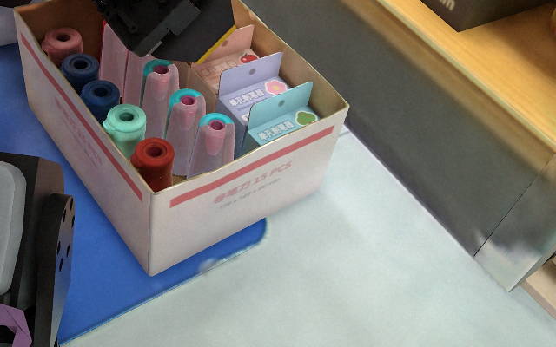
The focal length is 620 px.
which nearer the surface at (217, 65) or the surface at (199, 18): surface at (199, 18)
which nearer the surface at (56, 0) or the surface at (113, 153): surface at (113, 153)
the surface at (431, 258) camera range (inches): 18.0
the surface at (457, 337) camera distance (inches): 16.4
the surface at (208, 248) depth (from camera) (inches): 16.7
